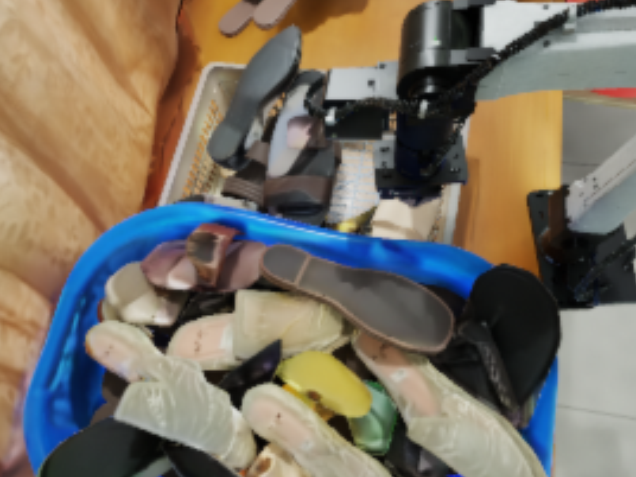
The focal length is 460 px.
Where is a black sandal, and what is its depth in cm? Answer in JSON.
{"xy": [490, 369], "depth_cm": 48.2}
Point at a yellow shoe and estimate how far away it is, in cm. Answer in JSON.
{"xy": [323, 376], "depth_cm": 51.4}
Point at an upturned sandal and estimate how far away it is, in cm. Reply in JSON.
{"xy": [378, 295], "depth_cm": 54.3}
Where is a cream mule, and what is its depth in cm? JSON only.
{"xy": [452, 430], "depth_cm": 44.8}
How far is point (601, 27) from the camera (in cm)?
33.4
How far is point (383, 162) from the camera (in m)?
0.540
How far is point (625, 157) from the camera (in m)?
0.486
